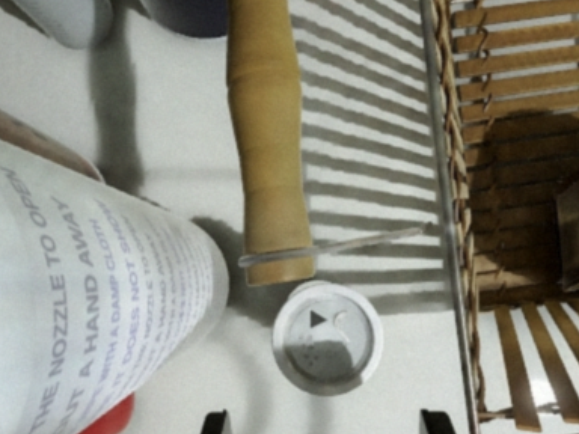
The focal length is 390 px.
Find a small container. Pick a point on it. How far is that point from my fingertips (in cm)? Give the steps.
Where the fingertips would meet: pixel (322, 422), depth ≈ 12.1 cm
Small container: pixel (320, 317), depth ≈ 14.5 cm
Ahead = object depth - fingertip depth = 14.5 - 12.1 = 2.4 cm
Right of the fingertips ≈ 0.0 cm
Down from the fingertips ≈ -3.0 cm
Total distance = sqrt(ahead^2 + right^2 + down^2) = sqrt(2.4^2 + 0.0^2 + (-3.0)^2) = 3.8 cm
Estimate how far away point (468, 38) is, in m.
0.224
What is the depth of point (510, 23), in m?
0.231
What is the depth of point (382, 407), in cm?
23.4
